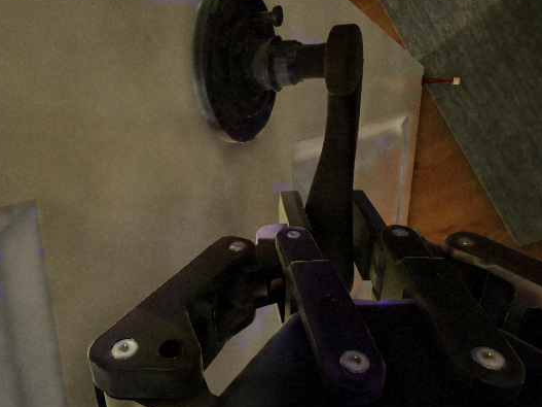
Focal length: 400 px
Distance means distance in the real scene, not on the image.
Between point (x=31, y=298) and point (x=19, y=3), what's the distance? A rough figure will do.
3 inches

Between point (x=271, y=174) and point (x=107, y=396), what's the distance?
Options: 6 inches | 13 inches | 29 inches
6 inches

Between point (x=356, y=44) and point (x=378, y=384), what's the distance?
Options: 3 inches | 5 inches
5 inches

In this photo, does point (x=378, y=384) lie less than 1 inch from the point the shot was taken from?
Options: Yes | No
No

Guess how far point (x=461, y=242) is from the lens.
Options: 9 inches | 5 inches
5 inches

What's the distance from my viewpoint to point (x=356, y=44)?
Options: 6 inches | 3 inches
6 inches

